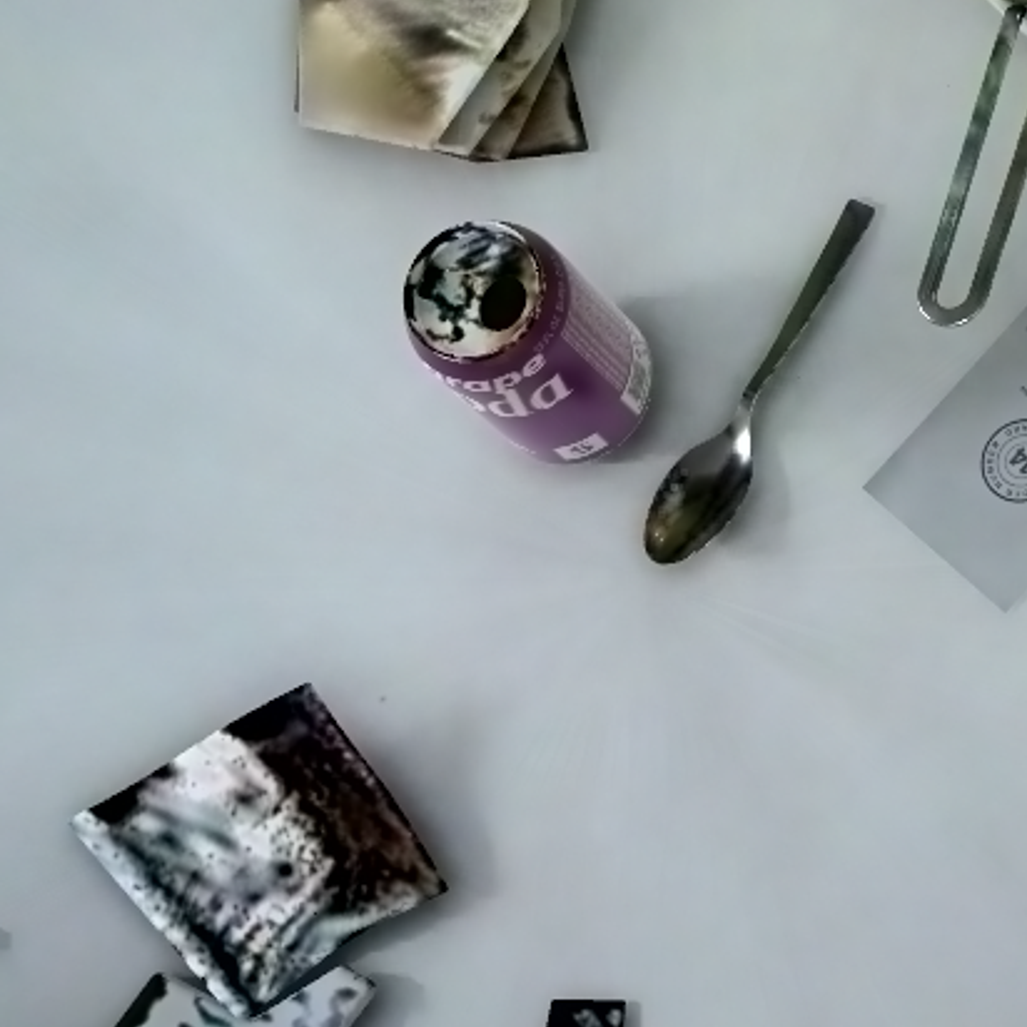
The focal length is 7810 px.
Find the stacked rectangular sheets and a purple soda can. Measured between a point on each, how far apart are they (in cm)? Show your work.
Stacked rectangular sheets: at (412, 6), depth ≈ 308.5 cm
Purple soda can: at (534, 335), depth ≈ 291.7 cm
Gap in the image plane ≈ 14.3 cm
Depth gap = 308.5 - 291.7 = 16.8 cm
Distance = √(gap in the image plane² + depth gap²) = √(14.3² + 16.8²) = 22.1 cm
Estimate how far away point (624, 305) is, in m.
3.040
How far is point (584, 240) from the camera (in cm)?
305.4
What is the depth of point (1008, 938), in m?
2.913
